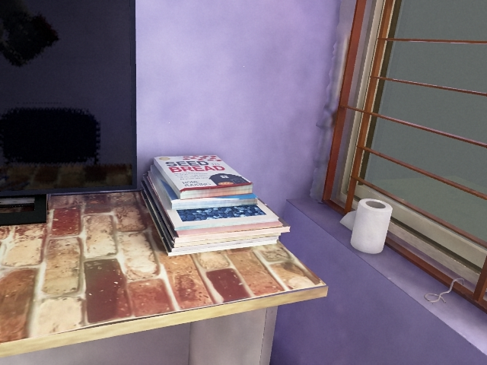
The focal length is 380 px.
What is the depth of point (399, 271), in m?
0.78
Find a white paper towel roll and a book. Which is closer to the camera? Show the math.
White paper towel roll: pixel (369, 237), depth ≈ 82.0 cm
Book: pixel (176, 239), depth ≈ 62.8 cm
Compare the depths: 62.8 < 82.0
Answer: book
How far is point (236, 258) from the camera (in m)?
0.66
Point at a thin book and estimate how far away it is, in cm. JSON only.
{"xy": [224, 243], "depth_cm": 67.5}
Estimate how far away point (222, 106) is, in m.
0.92
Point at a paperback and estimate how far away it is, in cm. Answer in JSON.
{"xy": [221, 178], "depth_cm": 78.2}
